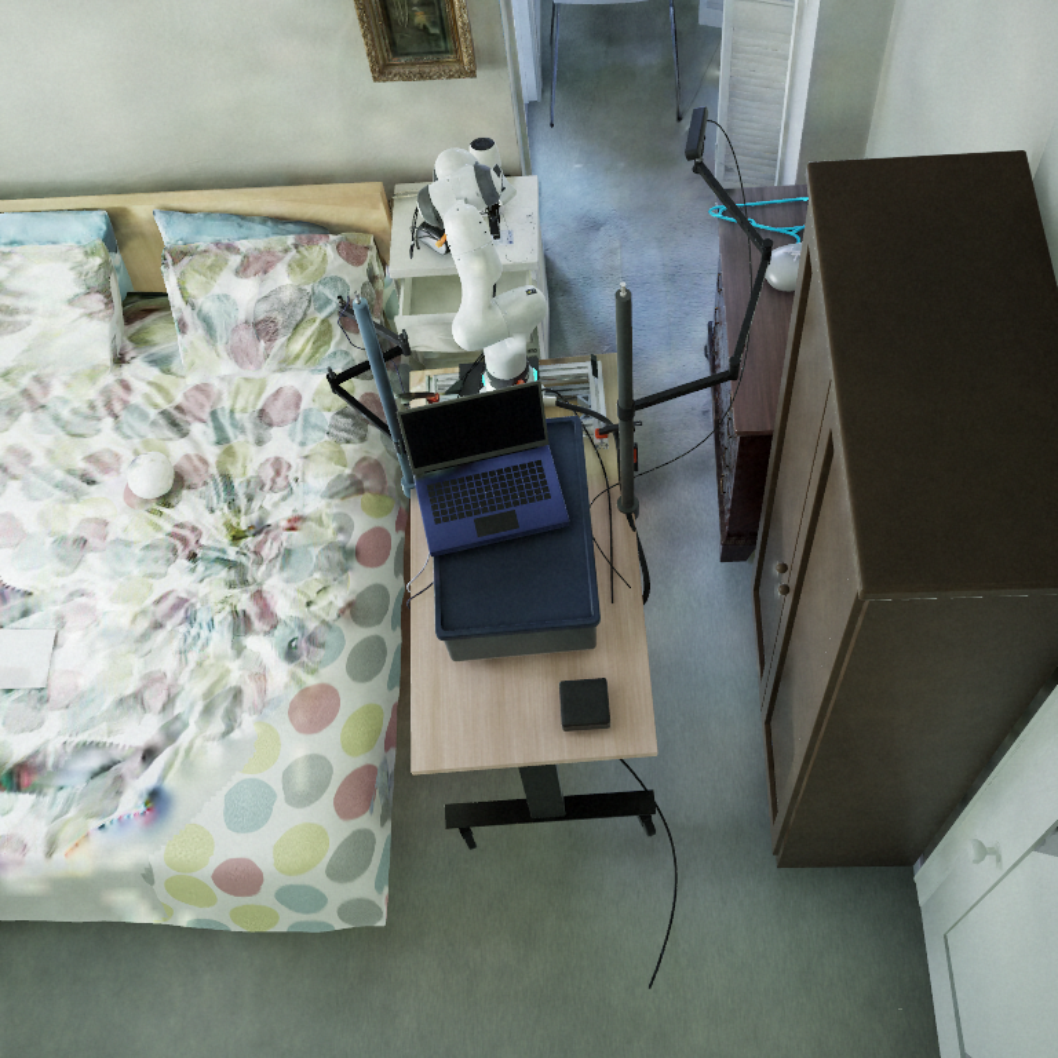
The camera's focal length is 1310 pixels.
The true width of the small black box is 0.12 metres.
To fit around the white ball, the fingers should spread 0.13 metres.
The laptop located at (503, 467) is roughly 0.35 metres across.
